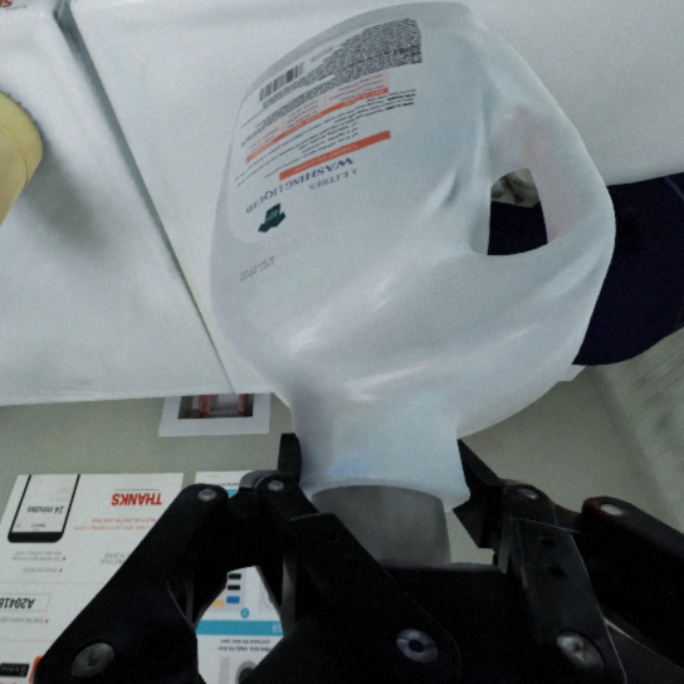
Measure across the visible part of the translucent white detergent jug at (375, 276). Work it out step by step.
Actual size: about 16.1 cm
Opposite edges: (232, 351), (593, 163)
Size in the image = sqrt((593 - 232)^2 + (351 - 163)^2) = 407 px
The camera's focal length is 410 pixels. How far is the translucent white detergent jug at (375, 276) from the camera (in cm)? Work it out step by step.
Depth = focal length * actual size / size in the image = 410 * 16.1 / 407 = 16.2 cm
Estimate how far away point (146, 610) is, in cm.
7.0
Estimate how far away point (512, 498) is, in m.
0.111
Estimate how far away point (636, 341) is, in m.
0.383
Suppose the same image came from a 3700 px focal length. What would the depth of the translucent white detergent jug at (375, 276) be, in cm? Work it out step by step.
Depth = focal length * actual size / size in the image = 3700 * 16.1 / 407 = 146.4 cm
